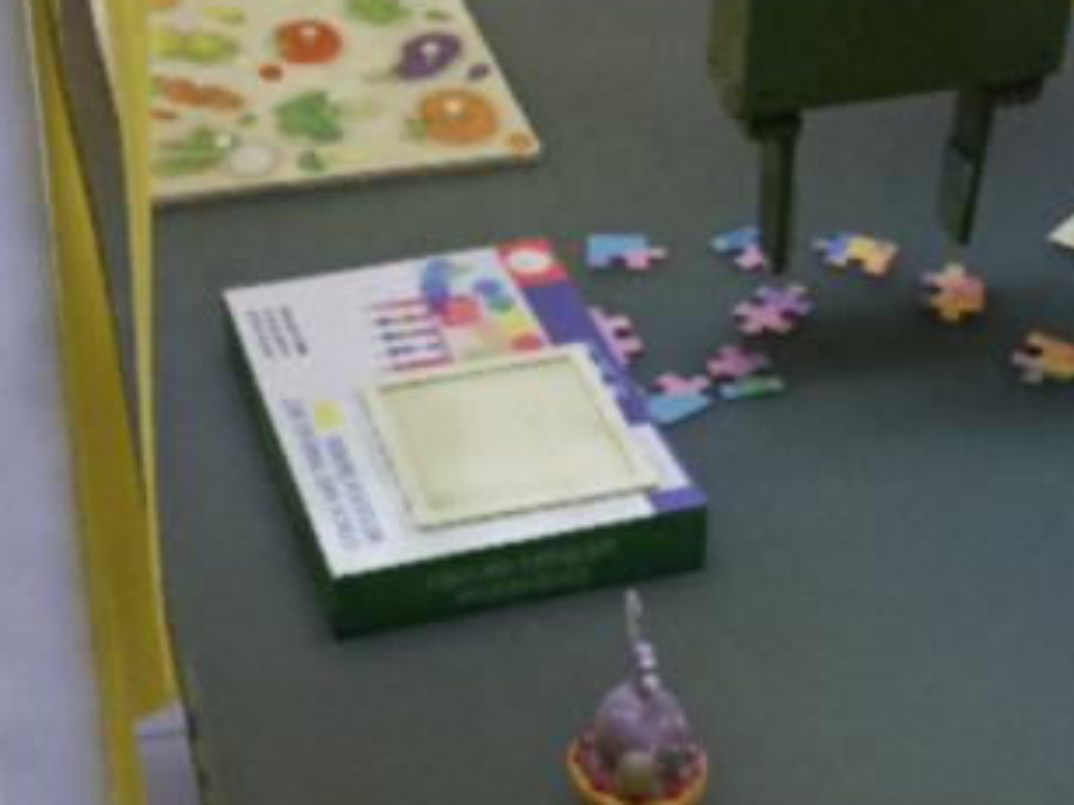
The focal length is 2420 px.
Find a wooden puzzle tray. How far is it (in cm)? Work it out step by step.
Pixel: (460, 432)
Endpoints: (384, 457), (622, 415)
Apparent size = sqrt((622 - 384)^2 + (457 - 415)^2) = 242 px
Real size: about 10.9 cm
Distance = focal length * real size / apparent size = 2420 * 10.9 / 242 = 109.0 cm
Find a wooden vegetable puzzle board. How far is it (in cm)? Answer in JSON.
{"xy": [225, 8], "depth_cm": 148.1}
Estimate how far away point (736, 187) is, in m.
1.31
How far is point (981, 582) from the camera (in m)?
1.04
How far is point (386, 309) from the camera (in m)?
1.16
